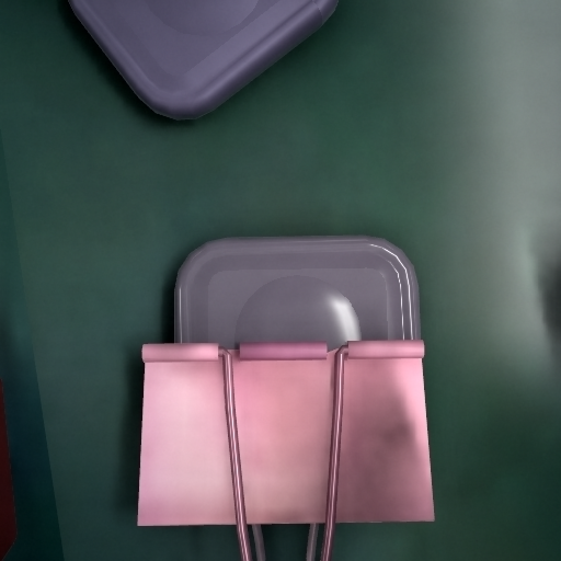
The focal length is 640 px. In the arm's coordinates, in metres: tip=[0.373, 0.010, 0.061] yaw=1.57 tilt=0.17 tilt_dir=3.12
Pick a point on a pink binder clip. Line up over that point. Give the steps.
Pink binder clip: at (213, 458)
Spot straight below the gripper: (286, 382)
Offset right in the picture ≈ -0.013 m
Offset up in the picture ≈ -0.013 m
Picture right, in the arm's axes = (cos(yaw), sin(yaw)) = (cos(1.57), sin(1.57)) = (0.001, 1.000)
Picture up, in the arm's axes = (-sin(yaw), cos(yaw)) = (-1.000, 0.001)
Move = offset right × picture right + offset up × picture up = -0.013 × (0.001, 1.000) + (-0.013) × (-1.000, 0.001) = (0.013, -0.013) m
Target = tip + move = (0.373, 0.010) + (0.013, -0.013) = (0.386, -0.003) m
Distance to move = √(0.013² + (-0.013)²) = 0.018 m
Lined up before moving (within 0.02 m)? 0.018 < 0.02, so yes
